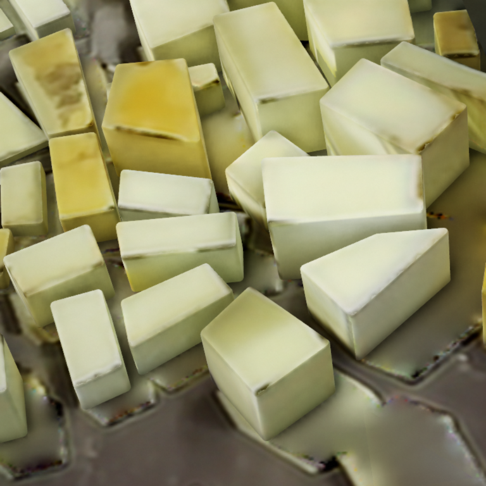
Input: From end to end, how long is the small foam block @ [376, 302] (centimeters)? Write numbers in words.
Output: Five centimetres.
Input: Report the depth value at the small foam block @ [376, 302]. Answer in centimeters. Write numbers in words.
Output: Fifty-two centimetres.
